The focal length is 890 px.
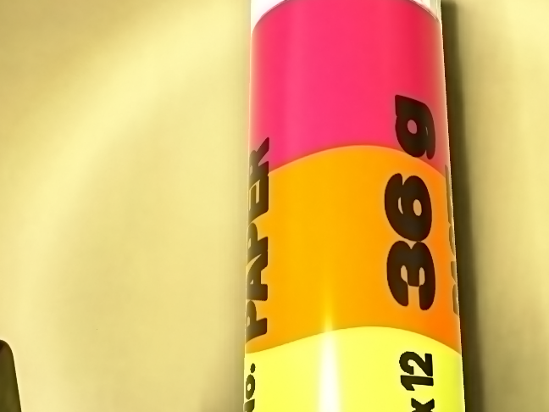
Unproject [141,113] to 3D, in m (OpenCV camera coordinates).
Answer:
(-0.022, -0.015, 0.151)

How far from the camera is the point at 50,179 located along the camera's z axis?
0.484 feet

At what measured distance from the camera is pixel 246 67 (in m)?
0.152

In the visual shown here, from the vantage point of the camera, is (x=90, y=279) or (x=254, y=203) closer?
(x=254, y=203)

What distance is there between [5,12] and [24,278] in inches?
1.65

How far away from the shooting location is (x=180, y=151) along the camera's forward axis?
0.486 feet

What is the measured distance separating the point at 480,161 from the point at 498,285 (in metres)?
0.021

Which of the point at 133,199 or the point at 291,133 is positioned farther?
the point at 133,199

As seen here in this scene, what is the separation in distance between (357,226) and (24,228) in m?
0.061

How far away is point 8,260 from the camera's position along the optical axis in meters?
0.143

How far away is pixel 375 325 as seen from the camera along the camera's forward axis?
0.346ft

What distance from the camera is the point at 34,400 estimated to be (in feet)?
0.450

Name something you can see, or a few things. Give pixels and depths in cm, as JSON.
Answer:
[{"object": "glue stick", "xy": [332, 242], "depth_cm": 10.9}]

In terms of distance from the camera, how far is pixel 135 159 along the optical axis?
5.83 inches

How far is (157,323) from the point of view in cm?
14.0

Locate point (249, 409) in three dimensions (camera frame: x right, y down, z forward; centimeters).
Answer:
(-0.3, 2.5, 11.2)
